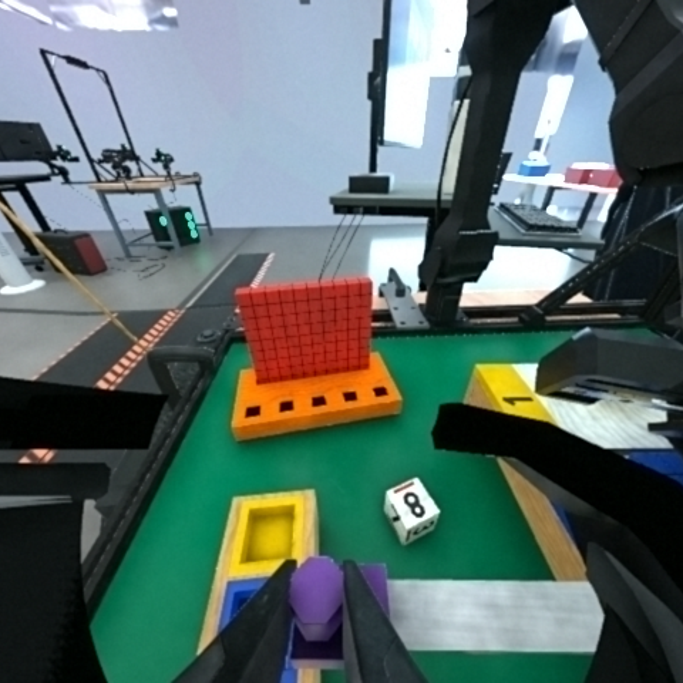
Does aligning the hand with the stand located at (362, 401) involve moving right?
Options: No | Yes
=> Yes
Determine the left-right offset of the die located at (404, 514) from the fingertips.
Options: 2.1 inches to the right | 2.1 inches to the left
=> 2.1 inches to the right
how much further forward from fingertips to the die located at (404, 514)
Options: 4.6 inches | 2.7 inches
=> 4.6 inches
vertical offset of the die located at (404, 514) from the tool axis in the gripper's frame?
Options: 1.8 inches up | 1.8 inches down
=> 1.8 inches down
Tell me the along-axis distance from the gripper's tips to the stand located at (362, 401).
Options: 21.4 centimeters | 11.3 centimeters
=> 21.4 centimeters
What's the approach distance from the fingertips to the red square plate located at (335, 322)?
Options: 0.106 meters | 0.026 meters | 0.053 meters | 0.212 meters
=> 0.212 meters
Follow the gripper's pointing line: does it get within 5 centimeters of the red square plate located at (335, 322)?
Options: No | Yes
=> No
